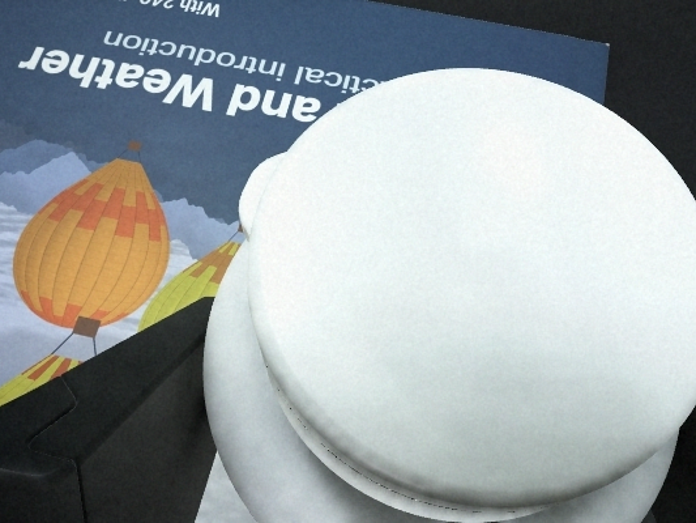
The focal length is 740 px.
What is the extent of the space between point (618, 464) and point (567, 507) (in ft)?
0.067

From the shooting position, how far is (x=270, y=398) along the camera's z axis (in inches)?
3.02

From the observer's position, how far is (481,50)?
22.6 centimetres

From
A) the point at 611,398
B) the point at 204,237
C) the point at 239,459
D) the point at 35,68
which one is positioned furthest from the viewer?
the point at 35,68

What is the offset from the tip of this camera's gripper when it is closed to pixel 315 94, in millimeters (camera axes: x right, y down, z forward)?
(-19, -60, 107)

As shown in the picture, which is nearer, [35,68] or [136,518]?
[136,518]

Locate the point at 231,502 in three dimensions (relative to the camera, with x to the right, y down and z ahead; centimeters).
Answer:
(-2.7, 5.6, 17.1)

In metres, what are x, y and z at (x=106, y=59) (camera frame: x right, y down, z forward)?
(-0.073, -0.061, 0.222)

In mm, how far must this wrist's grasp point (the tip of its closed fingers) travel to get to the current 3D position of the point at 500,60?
139

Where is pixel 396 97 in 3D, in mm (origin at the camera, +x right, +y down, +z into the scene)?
(4, -15, 68)

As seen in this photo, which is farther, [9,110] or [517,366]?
[9,110]

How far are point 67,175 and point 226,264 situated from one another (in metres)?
0.054

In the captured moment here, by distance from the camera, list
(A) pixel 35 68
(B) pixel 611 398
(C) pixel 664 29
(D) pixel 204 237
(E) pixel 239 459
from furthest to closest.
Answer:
(C) pixel 664 29 → (A) pixel 35 68 → (D) pixel 204 237 → (E) pixel 239 459 → (B) pixel 611 398

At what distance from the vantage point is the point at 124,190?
0.204 meters

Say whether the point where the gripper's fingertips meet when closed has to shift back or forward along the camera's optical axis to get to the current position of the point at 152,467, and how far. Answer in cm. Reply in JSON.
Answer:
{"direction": "back", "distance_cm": 3.6}

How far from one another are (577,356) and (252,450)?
0.116 ft

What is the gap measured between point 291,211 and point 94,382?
29 millimetres

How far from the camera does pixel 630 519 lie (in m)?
0.077

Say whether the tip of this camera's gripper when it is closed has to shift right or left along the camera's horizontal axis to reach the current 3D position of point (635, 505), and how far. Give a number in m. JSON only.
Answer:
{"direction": "right", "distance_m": 0.020}

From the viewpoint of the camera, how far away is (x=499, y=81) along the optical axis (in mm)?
69

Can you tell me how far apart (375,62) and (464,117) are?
163mm

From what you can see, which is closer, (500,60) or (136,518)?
(136,518)

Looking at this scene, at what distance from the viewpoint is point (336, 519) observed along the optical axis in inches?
2.88

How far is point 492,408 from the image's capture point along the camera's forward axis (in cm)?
5.6

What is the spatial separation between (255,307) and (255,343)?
2.0cm

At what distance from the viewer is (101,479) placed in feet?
0.208

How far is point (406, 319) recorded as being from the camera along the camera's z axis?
59 mm
